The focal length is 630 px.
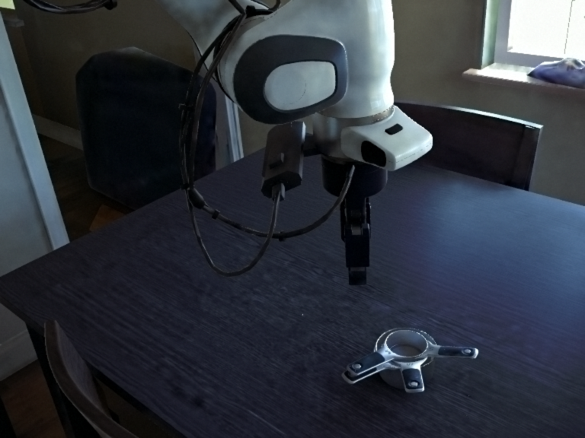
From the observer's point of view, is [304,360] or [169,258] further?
[169,258]

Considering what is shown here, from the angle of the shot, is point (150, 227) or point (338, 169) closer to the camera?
point (338, 169)

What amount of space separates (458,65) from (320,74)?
144.7cm

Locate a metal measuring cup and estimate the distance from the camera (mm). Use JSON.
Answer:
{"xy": [413, 374], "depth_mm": 844}

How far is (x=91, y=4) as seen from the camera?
546 mm

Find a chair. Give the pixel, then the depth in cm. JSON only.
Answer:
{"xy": [75, 379], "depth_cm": 83.7}

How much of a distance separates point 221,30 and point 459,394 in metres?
0.585

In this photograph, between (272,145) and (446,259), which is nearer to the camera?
(272,145)

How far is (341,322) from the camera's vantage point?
103.3cm

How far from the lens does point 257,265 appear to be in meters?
1.197

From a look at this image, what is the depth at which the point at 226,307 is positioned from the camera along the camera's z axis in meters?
1.088

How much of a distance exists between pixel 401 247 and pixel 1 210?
1312 millimetres

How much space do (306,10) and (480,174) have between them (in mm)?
1025

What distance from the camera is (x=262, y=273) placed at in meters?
1.171

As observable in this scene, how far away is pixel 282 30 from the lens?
0.579m

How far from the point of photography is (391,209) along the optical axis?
4.419ft

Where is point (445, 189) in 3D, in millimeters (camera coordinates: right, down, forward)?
(341, -66, 1408)

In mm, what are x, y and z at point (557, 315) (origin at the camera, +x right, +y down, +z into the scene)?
(425, 155, 1009)

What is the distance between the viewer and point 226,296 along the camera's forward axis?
1.117 m
